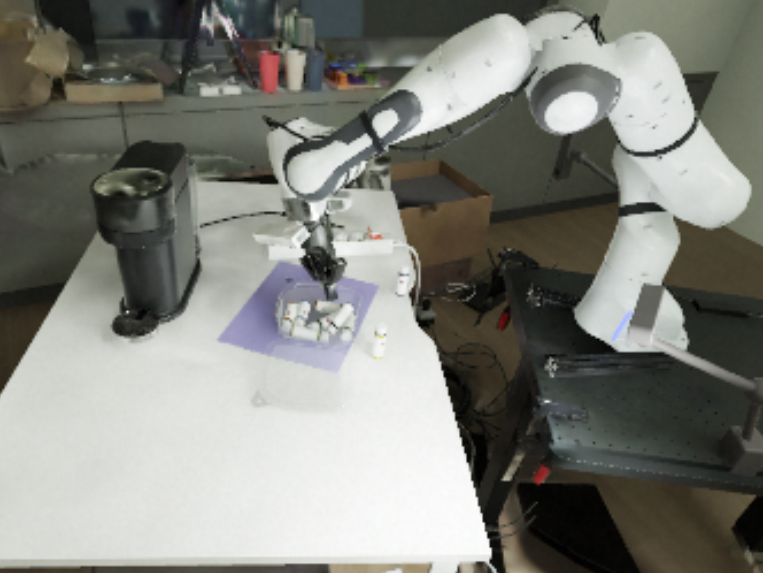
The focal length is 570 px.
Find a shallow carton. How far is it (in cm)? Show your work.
Location: (127, 88)
Endpoints: (64, 89), (183, 76)
Size in the image = sqrt((183 - 64)**2 + (89 - 76)**2) = 120 px
True size ~ 40.9 cm
Depth = focal length * true size / size in the image = 570 * 40.9 / 120 = 194.3 cm
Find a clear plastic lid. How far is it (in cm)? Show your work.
Location: (327, 373)
Endpoints: (271, 341), (351, 353)
Size in the image = sqrt((351 - 271)**2 + (353 - 341)**2) = 81 px
True size ~ 15.8 cm
Depth = focal length * true size / size in the image = 570 * 15.8 / 81 = 111.2 cm
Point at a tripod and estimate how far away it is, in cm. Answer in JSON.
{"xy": [201, 3], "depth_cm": 210.0}
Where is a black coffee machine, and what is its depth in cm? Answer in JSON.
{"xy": [125, 210], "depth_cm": 99.6}
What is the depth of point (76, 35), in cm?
208.4
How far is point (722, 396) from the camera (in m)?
1.14
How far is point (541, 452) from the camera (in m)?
1.52
